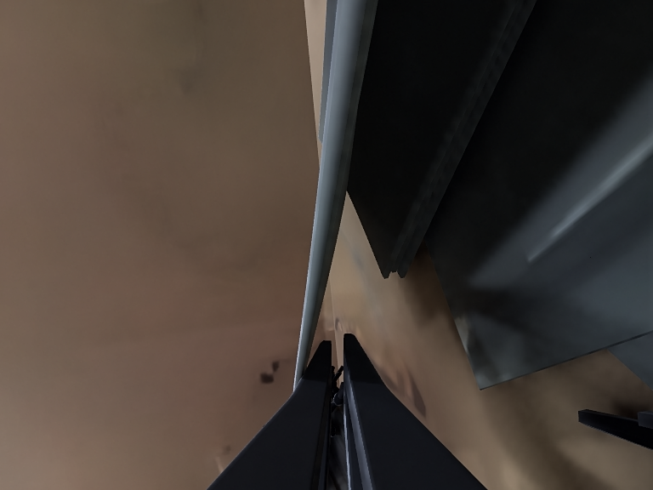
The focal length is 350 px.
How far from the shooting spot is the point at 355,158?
0.609ft

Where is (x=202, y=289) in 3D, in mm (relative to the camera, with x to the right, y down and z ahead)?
(-110, 40, 308)

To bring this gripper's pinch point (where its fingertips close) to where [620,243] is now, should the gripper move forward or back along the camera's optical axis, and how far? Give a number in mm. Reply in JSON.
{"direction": "back", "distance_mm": 40}

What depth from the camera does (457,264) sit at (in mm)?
130

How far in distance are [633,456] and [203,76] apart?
313mm

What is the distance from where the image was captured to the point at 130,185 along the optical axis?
0.922 ft

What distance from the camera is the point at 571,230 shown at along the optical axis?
0.082 m

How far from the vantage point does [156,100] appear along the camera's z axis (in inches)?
10.68

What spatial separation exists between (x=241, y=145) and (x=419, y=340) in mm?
210

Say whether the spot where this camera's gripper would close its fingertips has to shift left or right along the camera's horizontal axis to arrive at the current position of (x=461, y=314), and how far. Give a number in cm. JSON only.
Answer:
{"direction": "right", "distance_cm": 4.8}

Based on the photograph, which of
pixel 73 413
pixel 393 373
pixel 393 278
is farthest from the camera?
pixel 73 413

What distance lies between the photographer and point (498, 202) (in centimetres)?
10.4

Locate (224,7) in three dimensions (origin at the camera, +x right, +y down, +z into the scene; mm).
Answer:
(-78, -181, 265)

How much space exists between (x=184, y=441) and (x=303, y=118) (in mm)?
320

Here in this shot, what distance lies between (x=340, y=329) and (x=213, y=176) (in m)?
0.175

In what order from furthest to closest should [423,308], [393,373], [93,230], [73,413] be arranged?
[73,413]
[93,230]
[393,373]
[423,308]

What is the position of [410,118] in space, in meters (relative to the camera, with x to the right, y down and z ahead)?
(0.029, -0.043, 0.118)

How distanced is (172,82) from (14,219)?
0.164m

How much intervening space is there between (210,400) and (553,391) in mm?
308

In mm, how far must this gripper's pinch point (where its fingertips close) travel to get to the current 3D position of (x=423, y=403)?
96

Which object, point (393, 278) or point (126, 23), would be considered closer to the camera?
point (393, 278)

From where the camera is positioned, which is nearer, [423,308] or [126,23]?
[423,308]

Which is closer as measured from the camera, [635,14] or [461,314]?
[635,14]

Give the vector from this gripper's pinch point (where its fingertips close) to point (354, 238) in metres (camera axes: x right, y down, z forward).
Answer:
(0.017, -0.039, 0.132)

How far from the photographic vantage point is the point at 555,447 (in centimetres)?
10.2

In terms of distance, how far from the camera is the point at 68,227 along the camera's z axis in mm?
280

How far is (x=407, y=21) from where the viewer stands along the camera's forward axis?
0.112m
